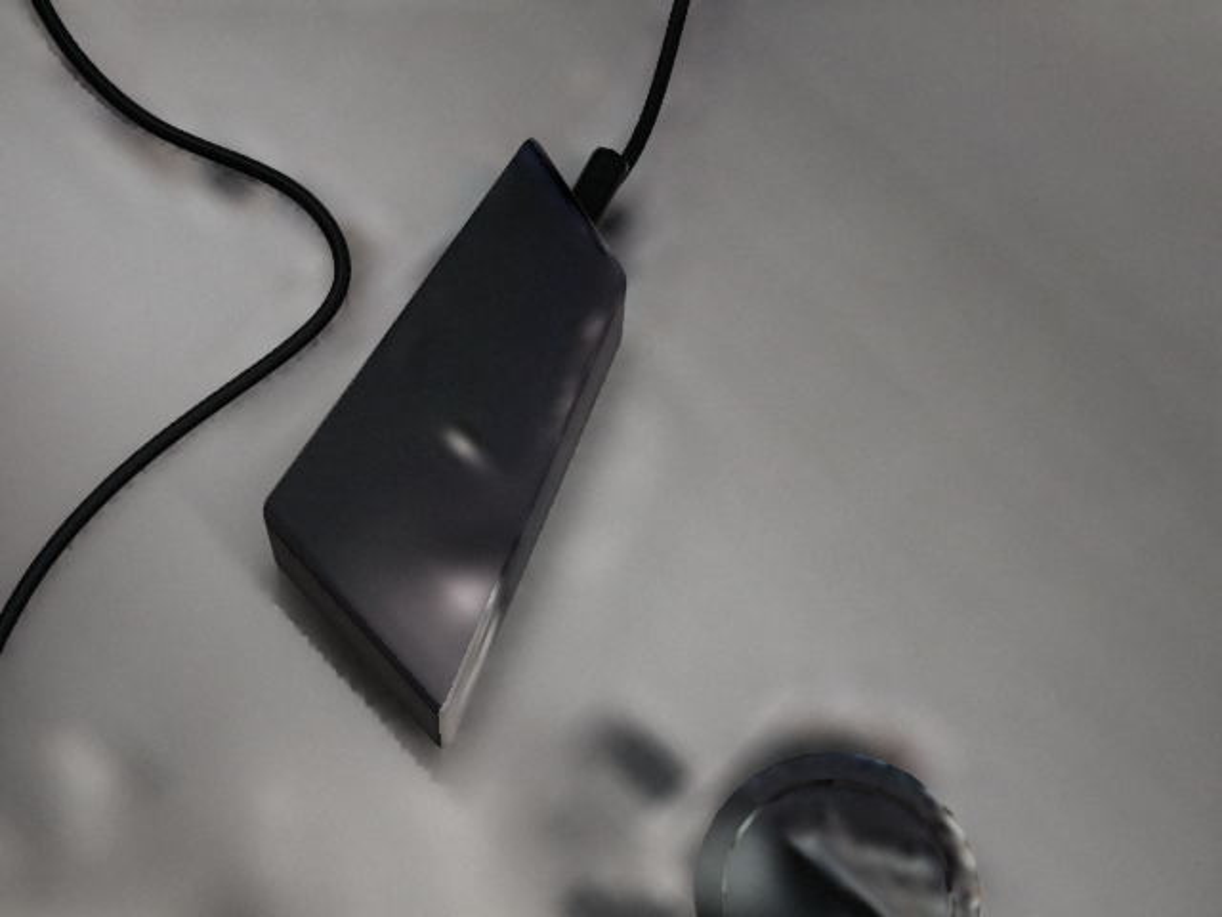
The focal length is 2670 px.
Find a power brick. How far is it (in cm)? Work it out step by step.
Pixel: (524, 319)
Edges: (348, 645), (552, 162)
Apparent size = √((552 − 348)² + (645 − 162)²) = 524 px
Real size ≈ 12.0 cm
Distance from the camera = focal length × real size ÷ apparent size = 2670 × 12.0 ÷ 524 = 61.1 cm
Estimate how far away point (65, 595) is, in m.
0.598
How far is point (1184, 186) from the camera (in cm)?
64.5
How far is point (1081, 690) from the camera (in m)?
0.597
